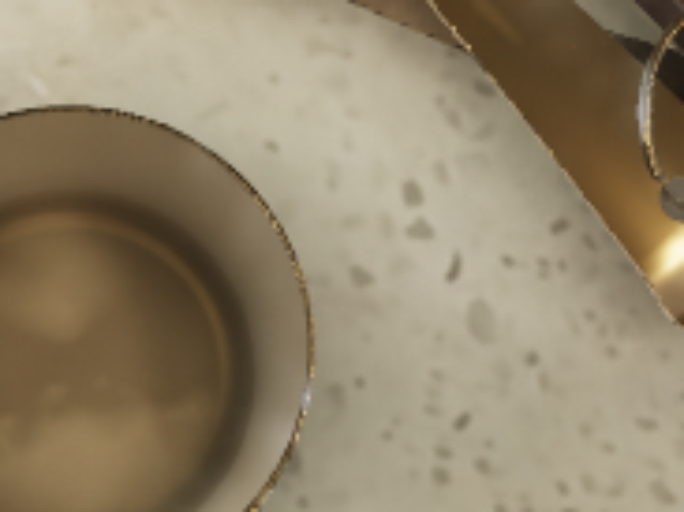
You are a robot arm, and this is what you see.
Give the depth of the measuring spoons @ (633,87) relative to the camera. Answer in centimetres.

25.4 centimetres.

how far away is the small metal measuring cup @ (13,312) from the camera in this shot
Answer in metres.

0.238 metres.

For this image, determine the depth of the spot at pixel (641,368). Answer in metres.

0.255 metres.

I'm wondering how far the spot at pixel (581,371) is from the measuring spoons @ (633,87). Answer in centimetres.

3.8 centimetres.

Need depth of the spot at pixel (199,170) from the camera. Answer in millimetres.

218 millimetres.

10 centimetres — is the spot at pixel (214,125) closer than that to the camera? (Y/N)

N.

